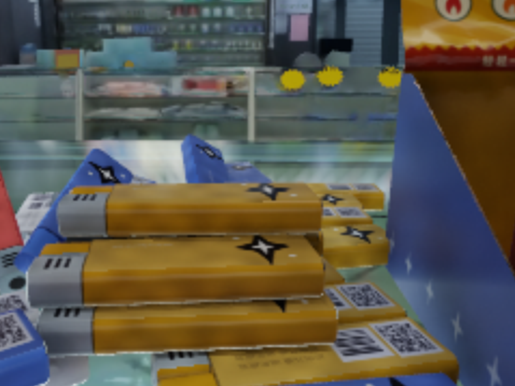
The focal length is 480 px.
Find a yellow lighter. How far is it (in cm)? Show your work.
Location: (203, 281)
Opposite edges: (26, 275), (322, 265)
Apparent span = √((322 - 26)² + (275 - 265)²) = 296 px
True span ≈ 8.1 cm
Distance from the camera = focal length × true span / apparent span = 480 × 8.1 / 296 = 13.1 cm
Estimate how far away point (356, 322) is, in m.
0.152
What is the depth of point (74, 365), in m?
0.134
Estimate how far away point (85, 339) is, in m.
0.128
